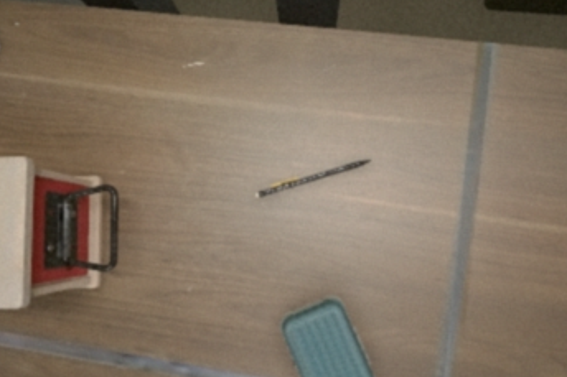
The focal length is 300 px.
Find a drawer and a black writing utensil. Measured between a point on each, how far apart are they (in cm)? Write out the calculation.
Drawer: pixel (56, 259), depth ≈ 34.4 cm
Black writing utensil: pixel (348, 167), depth ≈ 37.5 cm
Gap across the image ≈ 35.5 cm
Depth gap = 37.5 − 34.4 = 3.1 cm
Distance = √(gap across the image² + depth gap²) = √(35.5² + 3.1²) = 35.6 cm
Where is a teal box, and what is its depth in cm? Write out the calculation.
Position in the image: (328, 338)
Opposite edges: (298, 372), (362, 345)
Span in the image = √((362 − 298)² + (372 − 345)²) = 69 px
True span ≈ 7.6 cm
Depth = focal length × true span ÷ span in the image = 300 × 7.6 ÷ 69 = 33.0 cm
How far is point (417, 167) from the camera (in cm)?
37.6
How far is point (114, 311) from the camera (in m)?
0.398
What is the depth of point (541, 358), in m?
0.352
